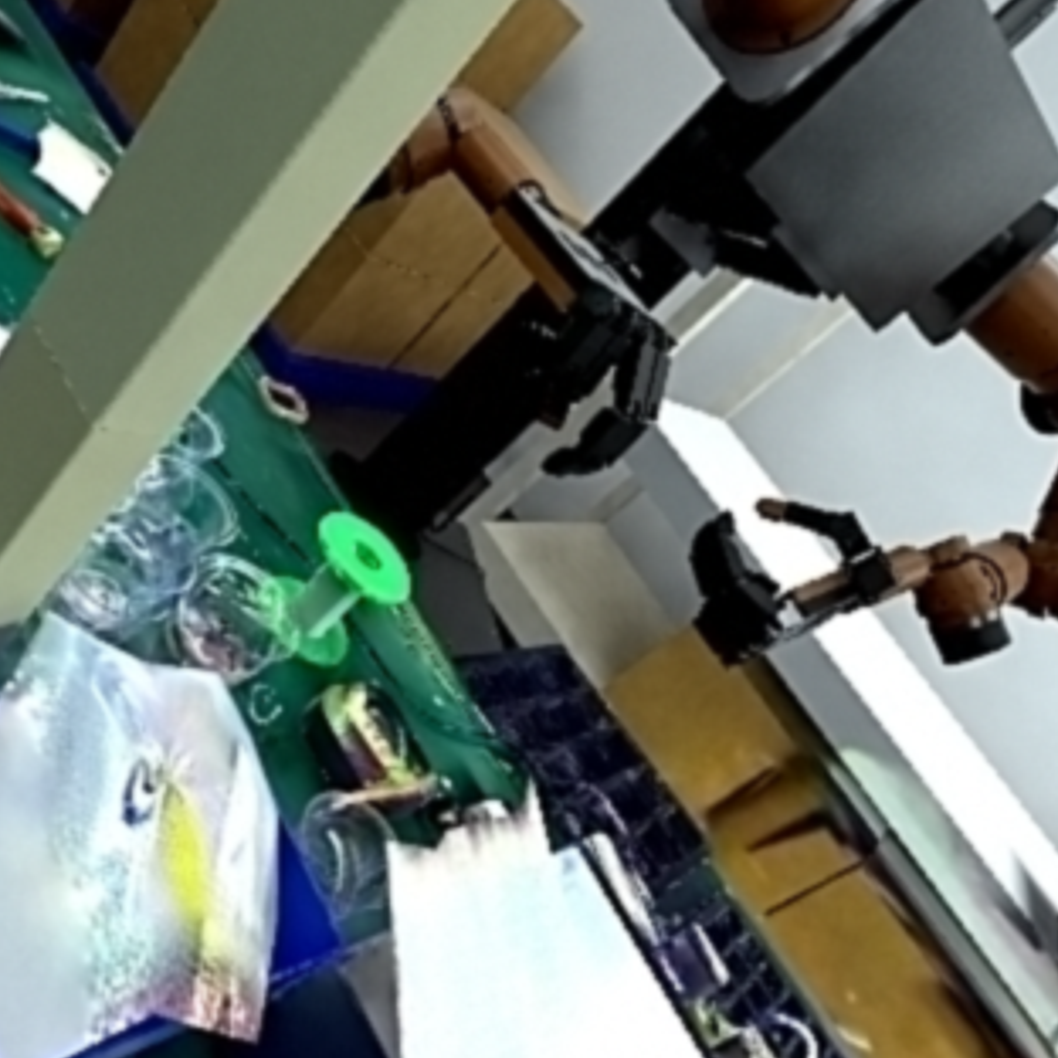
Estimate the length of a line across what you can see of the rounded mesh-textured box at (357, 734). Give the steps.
Physical span ≈ 9.4 cm
Opposite edges: (332, 689), (403, 816)
Span in the image = √((403 - 332)² + (816 - 689)²) = 145 px
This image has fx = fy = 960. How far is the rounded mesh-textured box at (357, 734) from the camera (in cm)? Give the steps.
Depth = focal length · physical span / span in the image = 960 · 9.4 / 145 = 62.2 cm
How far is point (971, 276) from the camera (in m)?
1.26
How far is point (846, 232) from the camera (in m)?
1.14
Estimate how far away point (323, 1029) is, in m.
0.41
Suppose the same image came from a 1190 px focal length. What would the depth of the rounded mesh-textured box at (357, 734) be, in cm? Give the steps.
Depth = focal length · physical span / span in the image = 1190 · 9.4 / 145 = 77.1 cm
